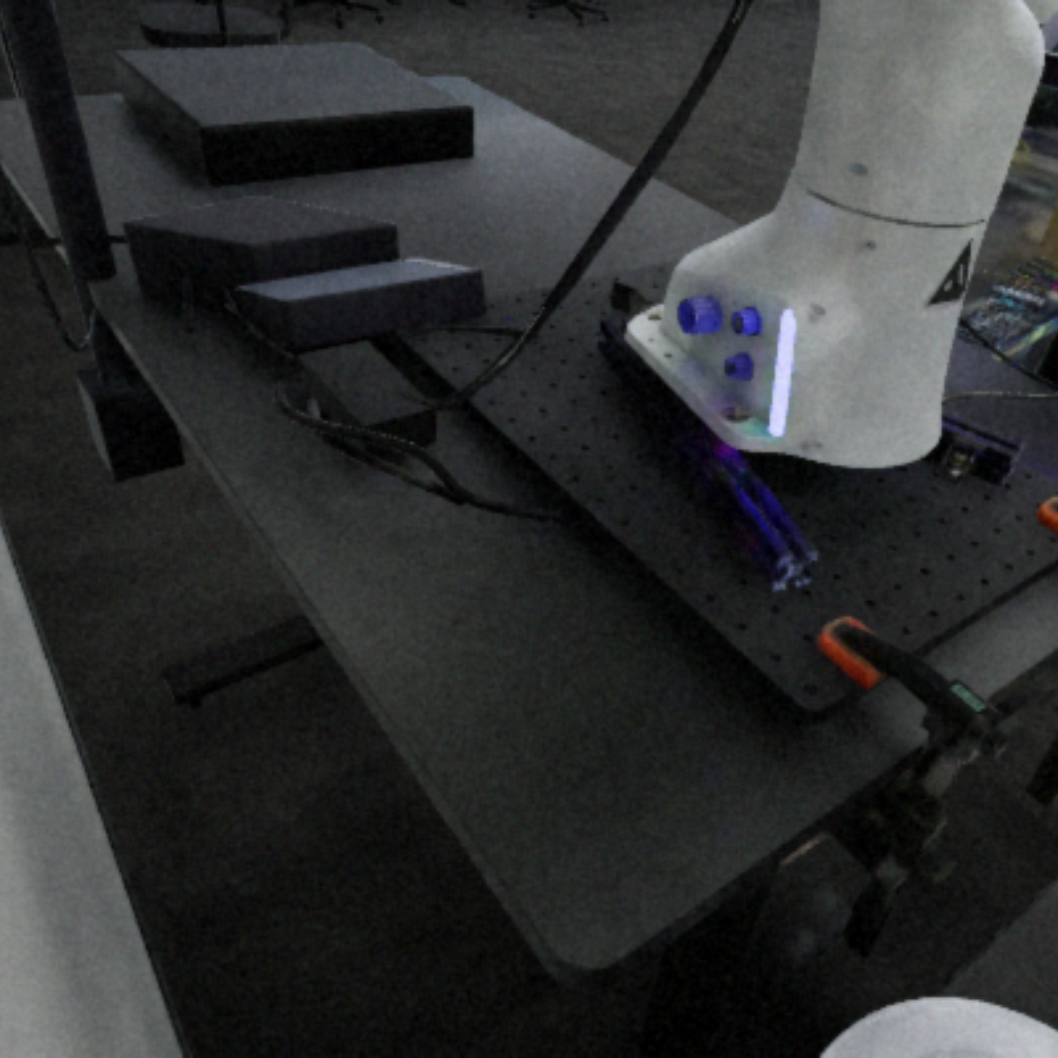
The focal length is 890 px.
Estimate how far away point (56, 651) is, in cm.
157.9
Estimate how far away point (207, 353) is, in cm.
65.6
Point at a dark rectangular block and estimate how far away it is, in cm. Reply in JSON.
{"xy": [392, 297], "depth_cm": 65.5}
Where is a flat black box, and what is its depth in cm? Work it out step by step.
Position in the image: (334, 128)
Edge pixels: (142, 119), (473, 108)
Size in pixels = √((473 − 142)² + (119 − 108)²) = 331 px
Actual size ≈ 36.0 cm
Depth = focal length × actual size ÷ size in pixels = 890 × 36.0 ÷ 331 = 96.8 cm
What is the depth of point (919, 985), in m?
1.303
